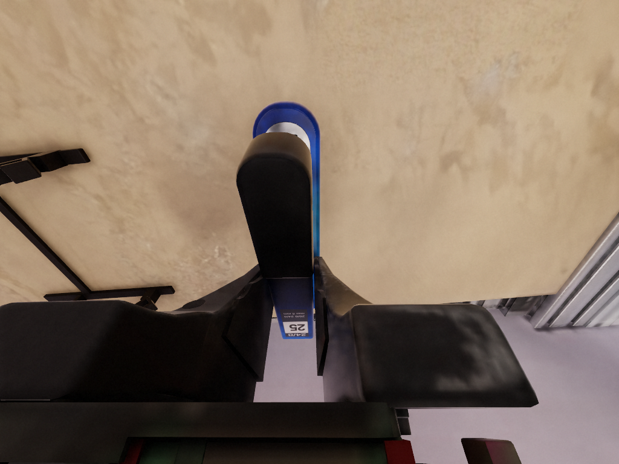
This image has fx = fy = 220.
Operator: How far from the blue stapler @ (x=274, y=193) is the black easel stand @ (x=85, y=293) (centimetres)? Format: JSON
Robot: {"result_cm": 31.6}
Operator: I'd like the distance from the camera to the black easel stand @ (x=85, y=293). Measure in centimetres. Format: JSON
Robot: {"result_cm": 25.5}
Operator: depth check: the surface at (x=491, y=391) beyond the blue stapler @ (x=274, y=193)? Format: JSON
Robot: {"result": false}
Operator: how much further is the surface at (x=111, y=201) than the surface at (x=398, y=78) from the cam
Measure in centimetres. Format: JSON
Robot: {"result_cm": 4.9}
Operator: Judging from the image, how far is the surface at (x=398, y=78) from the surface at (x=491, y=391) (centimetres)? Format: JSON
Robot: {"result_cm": 17.1}
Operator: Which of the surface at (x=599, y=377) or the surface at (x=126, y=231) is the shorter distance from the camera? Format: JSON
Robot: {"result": "surface at (x=126, y=231)"}
